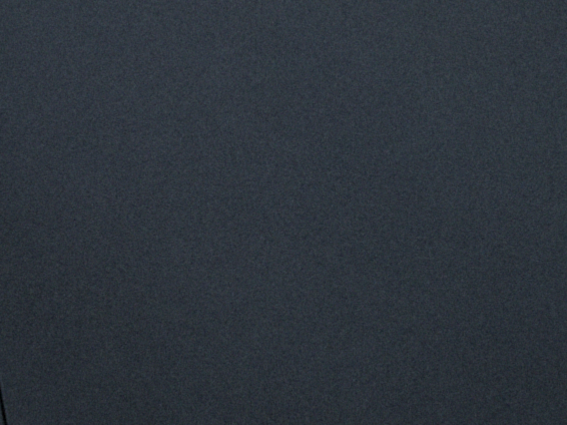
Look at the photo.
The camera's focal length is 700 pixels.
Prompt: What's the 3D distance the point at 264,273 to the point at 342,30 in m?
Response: 0.144

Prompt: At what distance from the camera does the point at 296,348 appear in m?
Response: 0.418

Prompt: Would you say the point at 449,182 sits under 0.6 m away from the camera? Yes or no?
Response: Yes.

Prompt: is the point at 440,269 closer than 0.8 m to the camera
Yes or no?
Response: Yes.

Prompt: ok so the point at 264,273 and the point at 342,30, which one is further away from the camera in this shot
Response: point at 264,273

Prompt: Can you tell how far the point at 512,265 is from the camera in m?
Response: 0.374

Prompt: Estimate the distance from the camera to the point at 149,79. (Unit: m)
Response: 0.377

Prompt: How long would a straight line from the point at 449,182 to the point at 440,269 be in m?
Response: 0.051

